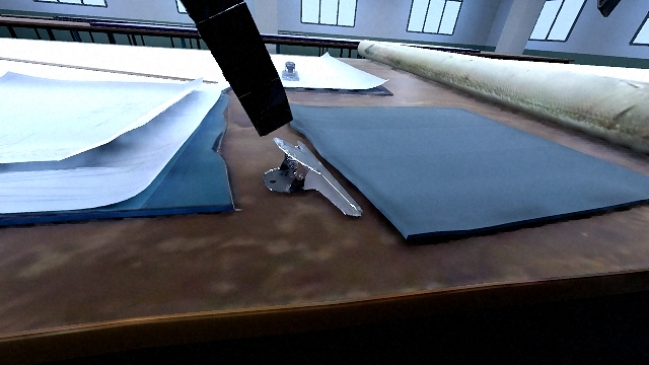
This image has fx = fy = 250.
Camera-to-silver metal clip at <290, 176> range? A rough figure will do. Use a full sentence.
Seen from the camera, the silver metal clip at <290, 176> lies at a depth of 24 cm.

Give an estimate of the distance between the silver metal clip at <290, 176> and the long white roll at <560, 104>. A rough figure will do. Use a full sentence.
A string stretched from the silver metal clip at <290, 176> to the long white roll at <560, 104> would measure 52 cm.

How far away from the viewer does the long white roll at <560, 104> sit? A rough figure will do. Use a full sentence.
The camera sees the long white roll at <560, 104> at a depth of 44 cm.

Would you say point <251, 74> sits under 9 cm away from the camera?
no

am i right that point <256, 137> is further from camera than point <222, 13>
yes

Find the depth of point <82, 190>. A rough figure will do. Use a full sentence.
Measured from the camera, point <82, 190> is 19 cm away.

